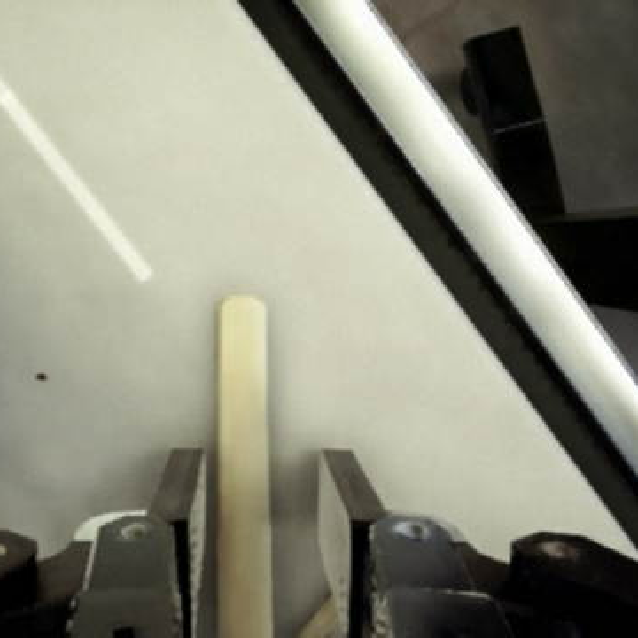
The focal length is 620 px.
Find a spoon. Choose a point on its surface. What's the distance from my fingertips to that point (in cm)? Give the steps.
Where the fingertips would meet: at (260, 492), depth ~ 13.5 cm
Spoon: at (241, 541), depth ~ 13.4 cm
Forward = object depth - fingertip depth = 13.4 - 13.5 = -0.1 cm
Right of the fingertips ~ -0.4 cm
Down from the fingertips ~ 1.0 cm
Total distance = sqrt(forward**2 + right**2 + down**2) = sqrt((-0.1)**2 + (-0.4)**2 + 1.0**2) = 1.1 cm
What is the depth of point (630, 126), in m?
0.963
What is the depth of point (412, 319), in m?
0.136
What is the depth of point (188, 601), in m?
0.099
